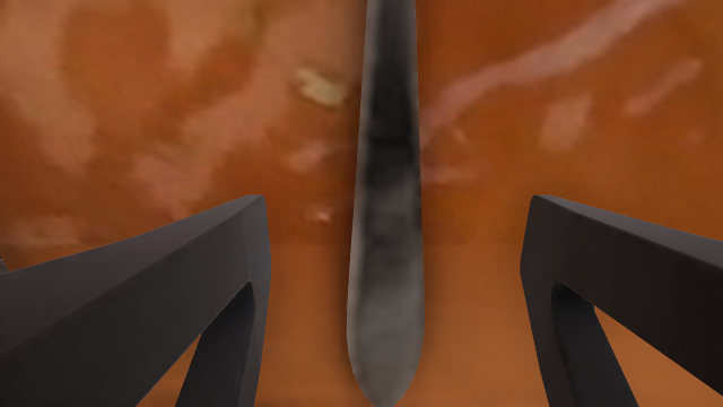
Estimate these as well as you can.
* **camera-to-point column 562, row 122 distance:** 10.7 centimetres
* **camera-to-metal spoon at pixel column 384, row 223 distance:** 10.2 centimetres
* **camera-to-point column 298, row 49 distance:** 10.3 centimetres
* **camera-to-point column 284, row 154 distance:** 10.9 centimetres
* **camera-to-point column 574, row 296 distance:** 7.8 centimetres
